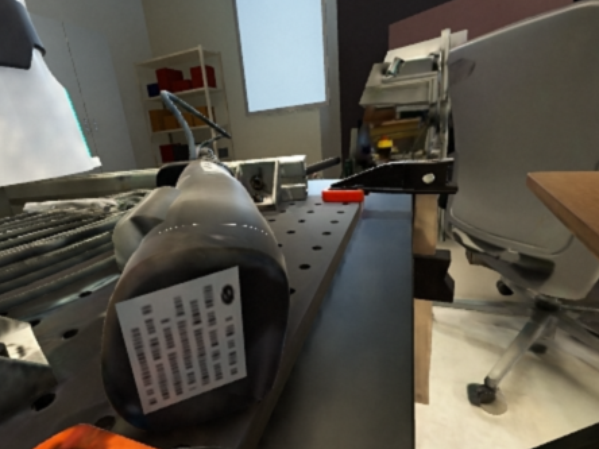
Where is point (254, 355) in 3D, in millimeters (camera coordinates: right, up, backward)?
(-13, -34, -77)

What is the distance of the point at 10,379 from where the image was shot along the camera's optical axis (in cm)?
7.6

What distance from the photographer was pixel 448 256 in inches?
10.72

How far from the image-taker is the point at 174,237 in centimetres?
6.6

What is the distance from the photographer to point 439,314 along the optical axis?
52.42 inches

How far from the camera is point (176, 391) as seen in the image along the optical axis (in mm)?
67

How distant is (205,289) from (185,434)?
0.137 ft

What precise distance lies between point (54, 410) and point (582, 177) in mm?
505

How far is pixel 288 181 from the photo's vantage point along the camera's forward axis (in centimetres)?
30.2

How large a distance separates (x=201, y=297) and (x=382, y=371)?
0.073 metres

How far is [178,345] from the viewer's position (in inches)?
2.47

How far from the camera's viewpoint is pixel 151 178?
29.5 centimetres

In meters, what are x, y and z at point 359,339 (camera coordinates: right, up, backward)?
(0.021, -0.045, -0.120)

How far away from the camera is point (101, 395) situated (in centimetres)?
8.3

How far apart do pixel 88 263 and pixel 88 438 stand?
15.2 cm

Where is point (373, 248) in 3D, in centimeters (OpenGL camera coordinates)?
(4.4, -1.7, -20.6)

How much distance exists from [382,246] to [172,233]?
164mm
